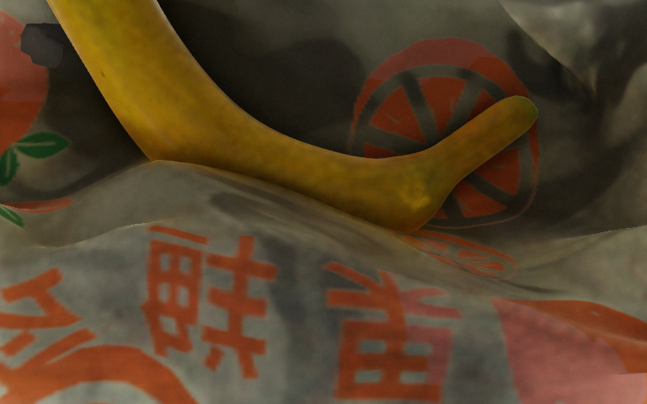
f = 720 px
the yellow banana at (141, 98) depth value: 17 cm
depth at the point at (430, 399): 12 cm
the point at (371, 162) depth from viewpoint: 19 cm
greater camera distance (the point at (51, 261), the point at (435, 242)): the point at (435, 242)
farther one between the point at (97, 69) and the point at (402, 359): the point at (97, 69)
range to the point at (501, 194): 21 cm
the yellow banana at (141, 98) distance from the point at (430, 399): 10 cm
